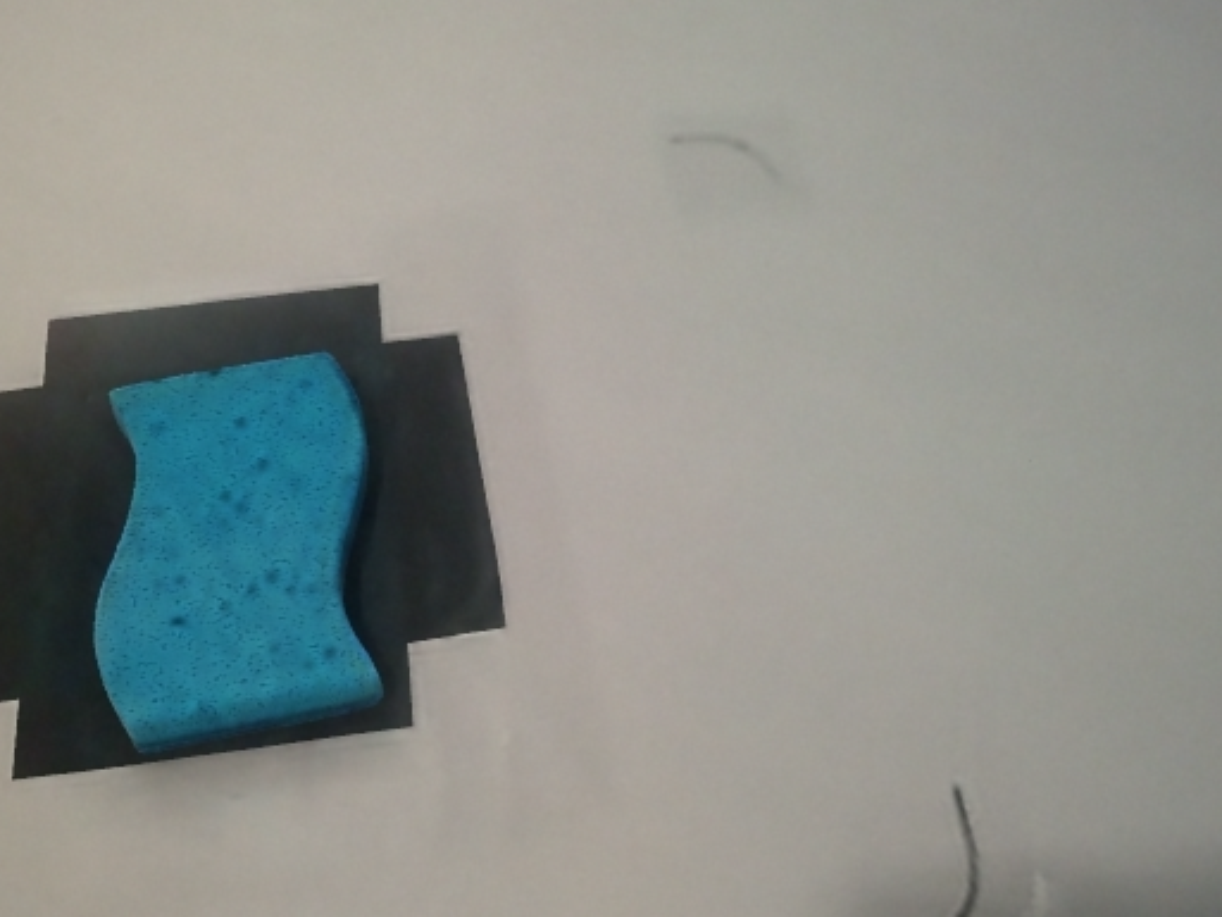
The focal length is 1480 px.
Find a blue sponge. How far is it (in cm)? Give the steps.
Pixel: (210, 487)
Edge pixels: (112, 560), (352, 545)
Apparent size = sqrt((352 - 112)^2 + (560 - 545)^2) = 240 px
Actual size: about 6.4 cm
Distance = focal length * actual size / apparent size = 1480 * 6.4 / 240 = 39.5 cm
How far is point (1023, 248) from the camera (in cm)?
49.5
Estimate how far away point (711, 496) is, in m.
0.44
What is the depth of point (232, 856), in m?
0.37
